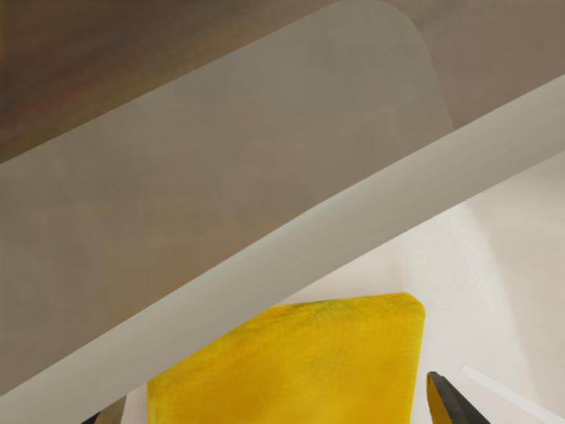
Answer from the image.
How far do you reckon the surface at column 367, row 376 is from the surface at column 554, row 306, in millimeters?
84

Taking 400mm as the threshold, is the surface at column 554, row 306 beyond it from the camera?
no

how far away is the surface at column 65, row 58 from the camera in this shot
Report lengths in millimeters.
101

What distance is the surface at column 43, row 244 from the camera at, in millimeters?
161

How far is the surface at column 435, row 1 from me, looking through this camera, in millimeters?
187

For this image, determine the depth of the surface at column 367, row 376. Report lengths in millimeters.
156

